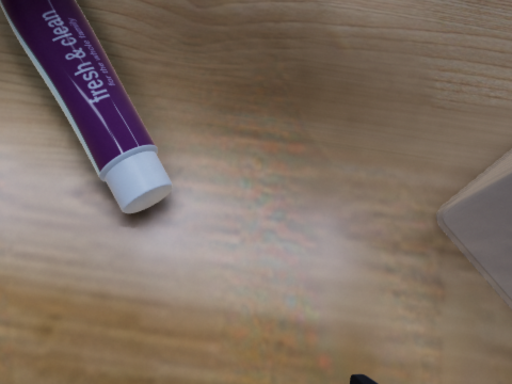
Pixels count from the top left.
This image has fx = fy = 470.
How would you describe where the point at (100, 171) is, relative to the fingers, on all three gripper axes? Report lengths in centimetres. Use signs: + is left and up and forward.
4, 2, 11
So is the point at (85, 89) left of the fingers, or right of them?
left
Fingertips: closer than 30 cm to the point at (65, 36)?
Yes
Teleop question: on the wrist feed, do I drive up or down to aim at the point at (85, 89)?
up
